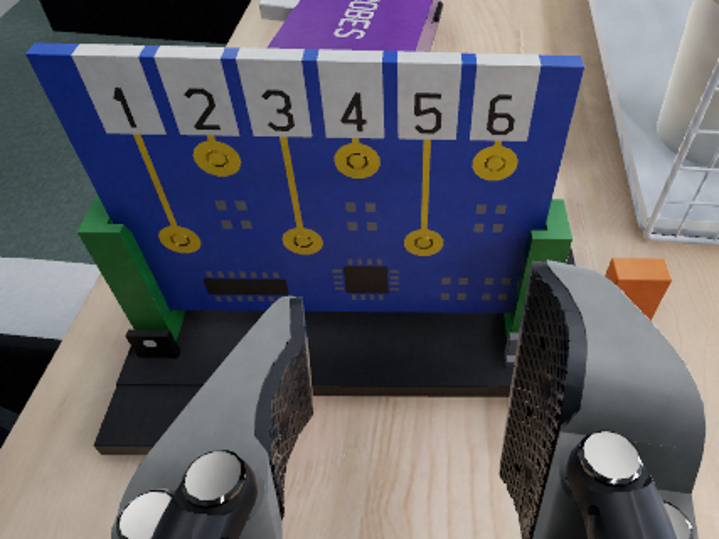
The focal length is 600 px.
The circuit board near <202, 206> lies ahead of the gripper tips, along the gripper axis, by 11 cm.
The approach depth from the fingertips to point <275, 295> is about 12 cm.
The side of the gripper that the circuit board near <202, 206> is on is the left.
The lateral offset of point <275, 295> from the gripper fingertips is 7 cm left.
